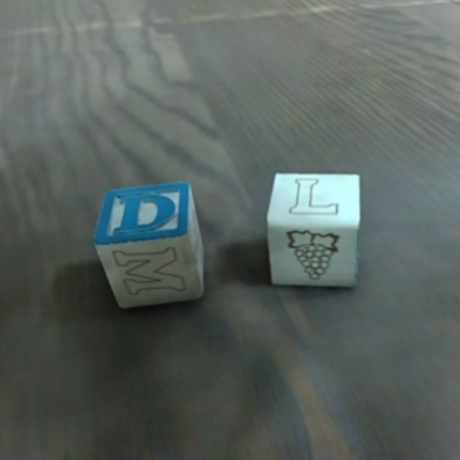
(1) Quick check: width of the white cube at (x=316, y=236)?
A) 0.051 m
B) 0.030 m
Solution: B
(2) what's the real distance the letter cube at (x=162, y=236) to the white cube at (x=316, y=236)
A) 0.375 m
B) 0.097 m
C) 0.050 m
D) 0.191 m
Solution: C
